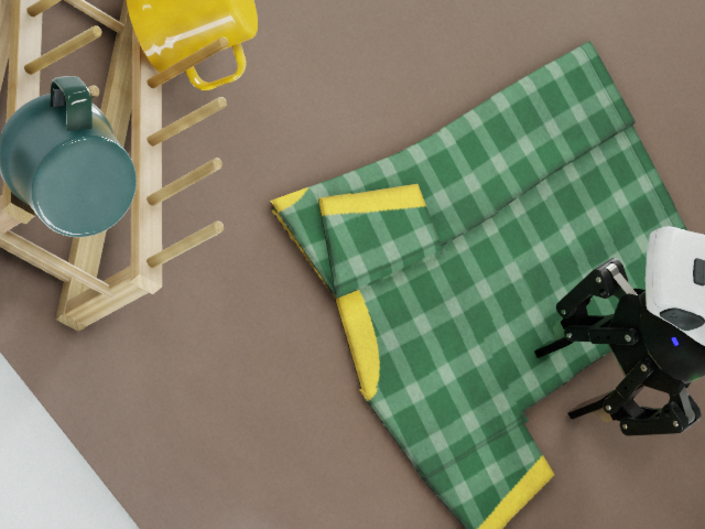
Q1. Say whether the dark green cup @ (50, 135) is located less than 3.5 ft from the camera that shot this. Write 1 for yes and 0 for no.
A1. 0

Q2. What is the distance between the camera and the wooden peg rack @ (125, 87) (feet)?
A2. 6.8

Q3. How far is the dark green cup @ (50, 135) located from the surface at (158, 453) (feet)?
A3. 0.9

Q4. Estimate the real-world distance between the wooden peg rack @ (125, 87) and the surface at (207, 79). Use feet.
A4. 0.3

